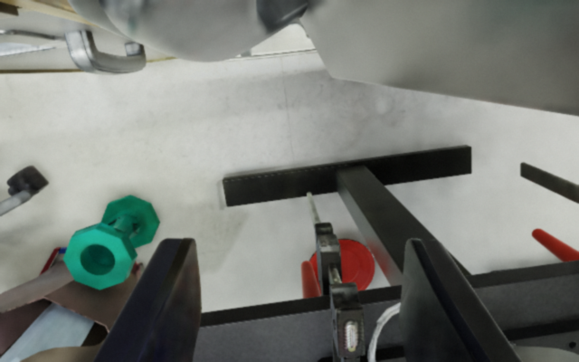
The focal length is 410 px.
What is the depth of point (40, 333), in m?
0.705
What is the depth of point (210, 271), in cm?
105.8
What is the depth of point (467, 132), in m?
0.995
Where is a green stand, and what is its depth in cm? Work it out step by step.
Position in the image: (90, 252)
Endpoints: (89, 226), (136, 257)
Span in pixels = √((136 - 89)² + (257 - 226)²) = 56 px
Actual span ≈ 10.9 cm
Depth = focal length · actual span / span in pixels = 410 · 10.9 / 56 = 79.8 cm
